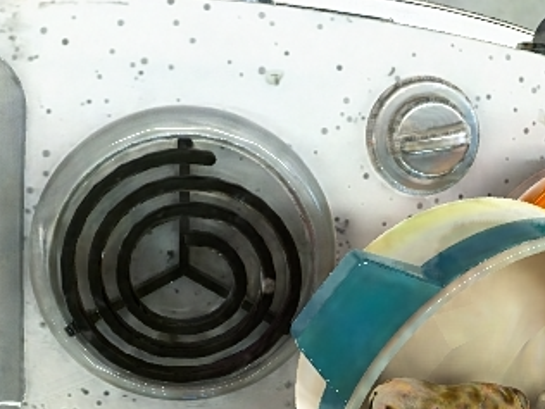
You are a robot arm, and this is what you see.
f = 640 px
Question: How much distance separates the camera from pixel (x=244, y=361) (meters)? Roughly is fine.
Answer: 0.27 m

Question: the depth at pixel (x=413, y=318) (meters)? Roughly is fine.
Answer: 0.14 m

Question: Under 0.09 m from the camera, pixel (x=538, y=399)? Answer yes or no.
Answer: no

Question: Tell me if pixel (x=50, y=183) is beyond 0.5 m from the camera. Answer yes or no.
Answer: no

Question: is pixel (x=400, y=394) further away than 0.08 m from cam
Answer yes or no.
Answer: yes

